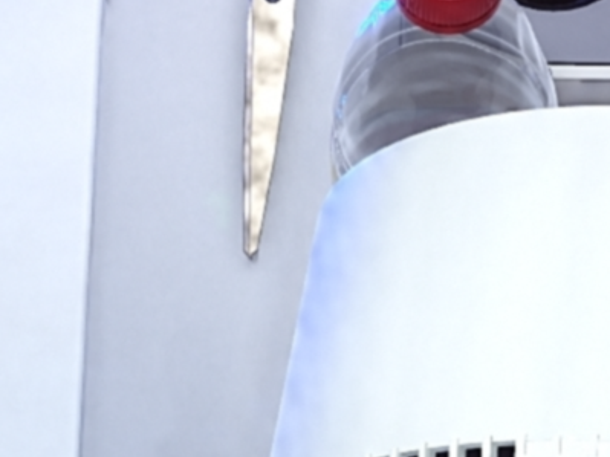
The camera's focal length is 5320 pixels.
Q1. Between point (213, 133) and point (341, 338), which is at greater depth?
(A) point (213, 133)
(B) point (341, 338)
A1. A

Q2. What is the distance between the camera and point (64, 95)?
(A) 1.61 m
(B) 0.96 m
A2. A

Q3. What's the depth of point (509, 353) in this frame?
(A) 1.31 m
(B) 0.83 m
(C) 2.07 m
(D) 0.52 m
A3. A

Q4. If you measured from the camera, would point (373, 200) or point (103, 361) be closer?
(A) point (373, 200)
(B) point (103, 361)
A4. A

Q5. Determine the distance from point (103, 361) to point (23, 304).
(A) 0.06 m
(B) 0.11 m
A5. A

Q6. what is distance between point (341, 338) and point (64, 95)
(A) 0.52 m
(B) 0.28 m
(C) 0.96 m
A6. B

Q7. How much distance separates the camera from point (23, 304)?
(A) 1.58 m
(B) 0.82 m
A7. A

